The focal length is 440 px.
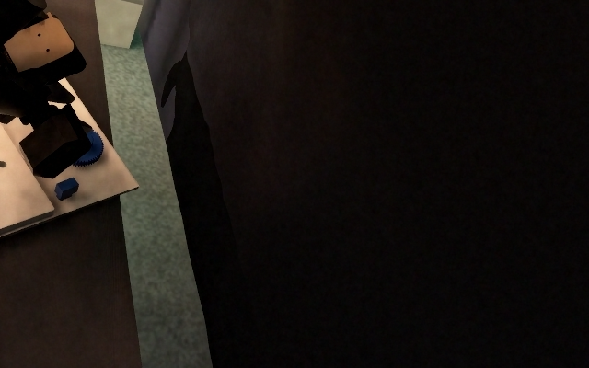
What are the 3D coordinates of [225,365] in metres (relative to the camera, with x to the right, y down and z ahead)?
(-0.202, 0.536, 1.299)

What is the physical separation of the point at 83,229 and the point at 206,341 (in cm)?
98.9

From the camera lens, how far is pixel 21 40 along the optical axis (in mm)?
426

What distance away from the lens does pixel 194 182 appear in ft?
4.981

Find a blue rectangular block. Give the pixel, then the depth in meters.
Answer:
(66, 188), 0.510 meters

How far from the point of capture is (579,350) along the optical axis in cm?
43.6

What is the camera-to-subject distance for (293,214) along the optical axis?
39.61 inches

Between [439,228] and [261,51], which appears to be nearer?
[439,228]

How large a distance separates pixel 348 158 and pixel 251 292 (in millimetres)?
551

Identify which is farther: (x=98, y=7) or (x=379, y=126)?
(x=98, y=7)

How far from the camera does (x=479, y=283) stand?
54.1 cm

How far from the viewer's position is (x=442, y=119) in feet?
1.865

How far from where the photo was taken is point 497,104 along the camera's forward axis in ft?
1.616

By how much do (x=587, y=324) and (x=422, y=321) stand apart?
25.7 centimetres

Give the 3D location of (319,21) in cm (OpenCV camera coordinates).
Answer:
(4.8, -30.9, 83.8)

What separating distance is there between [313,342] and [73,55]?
745 millimetres

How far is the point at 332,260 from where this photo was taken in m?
0.881

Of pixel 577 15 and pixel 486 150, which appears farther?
pixel 486 150
